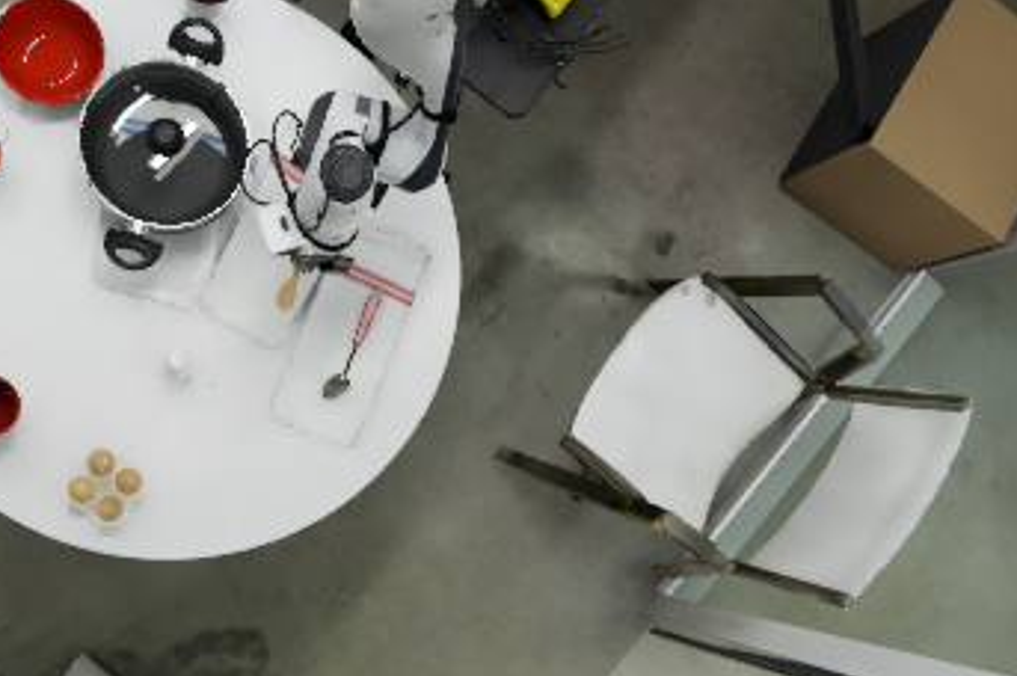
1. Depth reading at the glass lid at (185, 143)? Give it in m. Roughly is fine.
1.7
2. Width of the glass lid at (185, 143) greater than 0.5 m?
no
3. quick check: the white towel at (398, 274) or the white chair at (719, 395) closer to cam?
white towel
